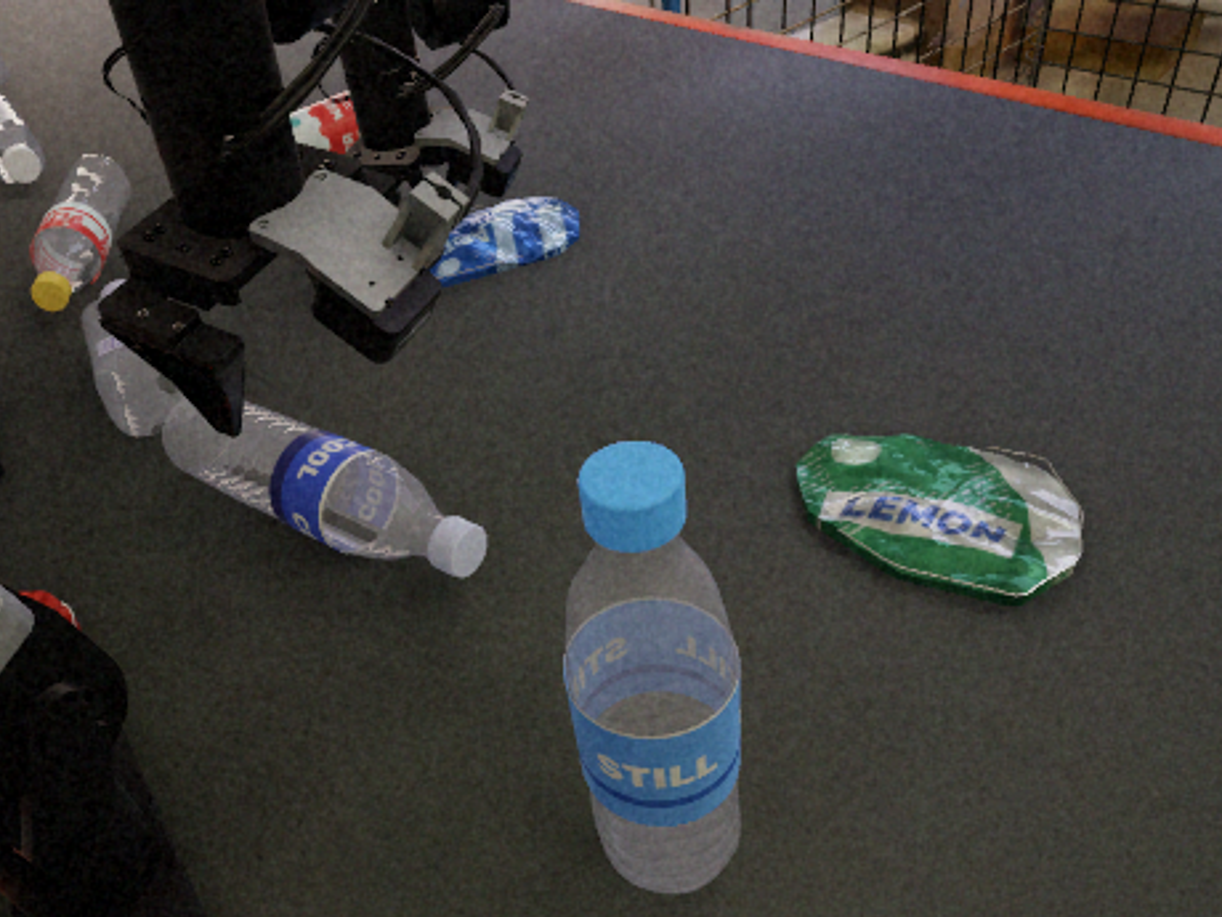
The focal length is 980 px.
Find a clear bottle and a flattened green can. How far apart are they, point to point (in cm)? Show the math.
Clear bottle: pixel (280, 466), depth ≈ 56.2 cm
Flattened green can: pixel (986, 554), depth ≈ 47.7 cm
Gap in the image plane ≈ 36.6 cm
Depth gap = 56.2 − 47.7 = 8.5 cm
Straight-line distance = √(gap in the image plane² + depth gap²) = √(36.6² + 8.5²) = 37.6 cm
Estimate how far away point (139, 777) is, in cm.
47.4
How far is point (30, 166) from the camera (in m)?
1.099
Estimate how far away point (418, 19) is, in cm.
72.0
